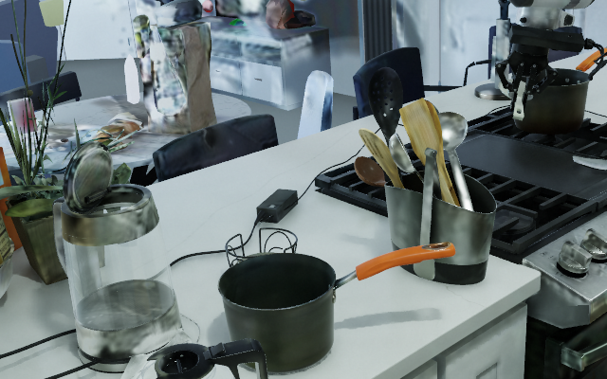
> Need to know how much deeper the green potted plant at (33,233) is than the electric kettle at (115,276). Use cm. Leave out the unit.
26.3
> Depth reading at the spot at pixel (194,236) in cm? Leave out the unit.
146.9
> Guess how far the saucepan at (294,316) is from the lens. Use cm. Leave out the unit.
97.5
> From the camera, how far is the spot at pixel (364,77) in cm? Leave out the unit.
253.4
